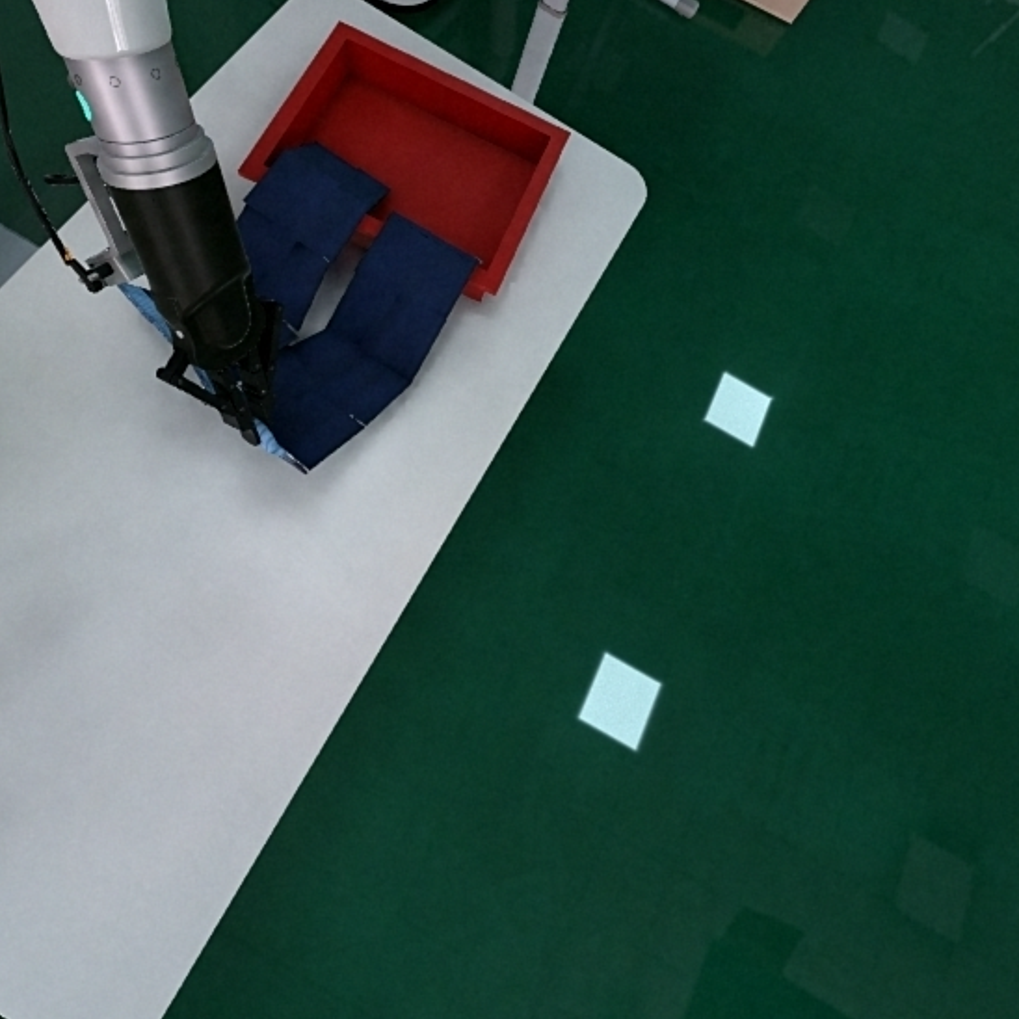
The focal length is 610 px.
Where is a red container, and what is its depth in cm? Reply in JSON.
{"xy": [488, 145], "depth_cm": 87.5}
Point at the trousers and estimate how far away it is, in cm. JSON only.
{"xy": [408, 311], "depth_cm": 74.1}
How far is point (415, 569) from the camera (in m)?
0.704
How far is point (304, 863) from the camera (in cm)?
123.8
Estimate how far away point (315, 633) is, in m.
0.669
